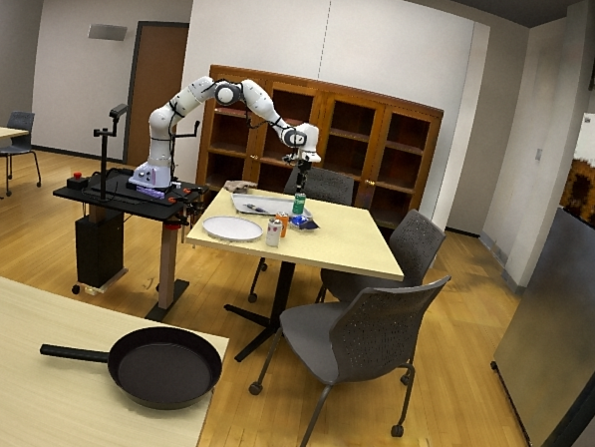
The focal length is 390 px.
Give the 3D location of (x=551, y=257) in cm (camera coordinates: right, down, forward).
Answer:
(140.6, 17.9, 182.1)

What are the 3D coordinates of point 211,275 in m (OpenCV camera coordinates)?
(-0.607, 0.372, 2.686)

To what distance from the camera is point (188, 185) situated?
2103mm

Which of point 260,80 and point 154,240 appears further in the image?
point 154,240

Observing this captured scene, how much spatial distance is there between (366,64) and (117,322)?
2888 mm

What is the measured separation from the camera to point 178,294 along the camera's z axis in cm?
219.9

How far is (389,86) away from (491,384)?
95.24 inches

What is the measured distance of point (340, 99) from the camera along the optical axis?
2741 mm

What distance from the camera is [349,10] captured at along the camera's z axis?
2924 mm

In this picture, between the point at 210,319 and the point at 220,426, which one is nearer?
the point at 220,426

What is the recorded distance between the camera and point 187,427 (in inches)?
25.96

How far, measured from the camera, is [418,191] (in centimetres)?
290.0

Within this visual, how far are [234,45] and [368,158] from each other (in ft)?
4.990

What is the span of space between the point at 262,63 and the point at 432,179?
1.796 meters

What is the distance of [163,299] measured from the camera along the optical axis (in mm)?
2006

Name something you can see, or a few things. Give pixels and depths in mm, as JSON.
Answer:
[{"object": "gray chair", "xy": [319, 337], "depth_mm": 1525}, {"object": "round plate", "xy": [218, 226], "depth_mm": 1655}, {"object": "dark frying pan", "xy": [151, 366], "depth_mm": 789}]

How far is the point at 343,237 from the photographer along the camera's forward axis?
6.063 feet

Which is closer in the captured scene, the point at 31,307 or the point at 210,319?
the point at 31,307
